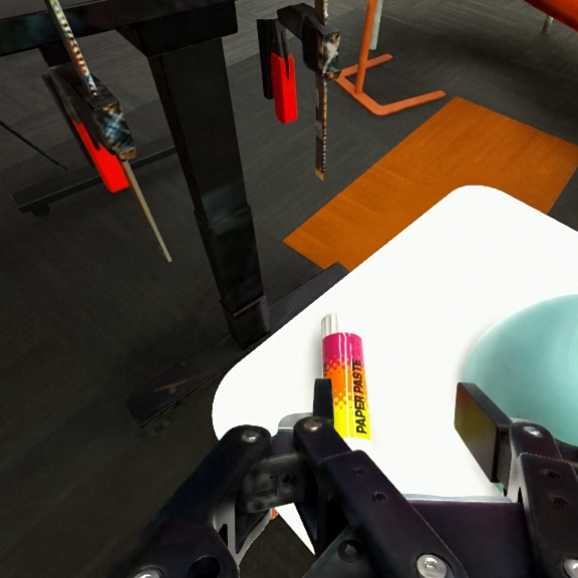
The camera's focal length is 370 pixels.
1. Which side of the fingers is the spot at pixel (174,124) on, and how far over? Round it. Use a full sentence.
In the left-right direction, the spot at pixel (174,124) is displaced from the claw by 0.20 meters to the left.
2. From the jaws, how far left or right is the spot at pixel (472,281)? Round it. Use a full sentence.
The left-right offset of the spot at pixel (472,281) with respect to the end effector is 0.10 meters to the right.
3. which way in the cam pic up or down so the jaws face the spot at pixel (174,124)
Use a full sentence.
To be aimed dead at the spot at pixel (174,124), I should move in my camera view up.
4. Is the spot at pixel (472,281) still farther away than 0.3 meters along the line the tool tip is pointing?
no
